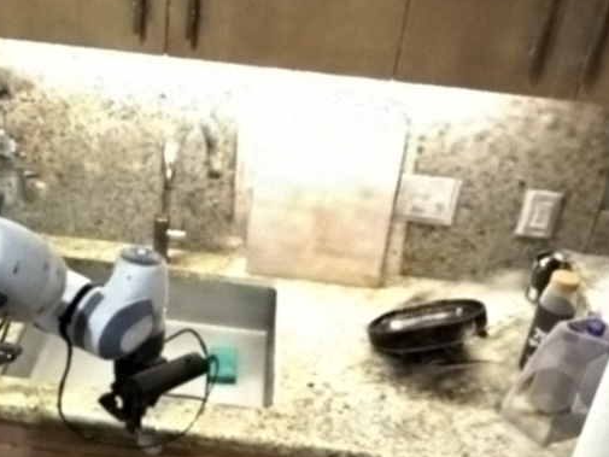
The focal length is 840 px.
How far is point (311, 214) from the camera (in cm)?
191.3
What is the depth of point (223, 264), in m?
2.00
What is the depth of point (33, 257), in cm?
95.8
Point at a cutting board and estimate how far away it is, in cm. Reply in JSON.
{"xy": [355, 165], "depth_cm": 186.9}
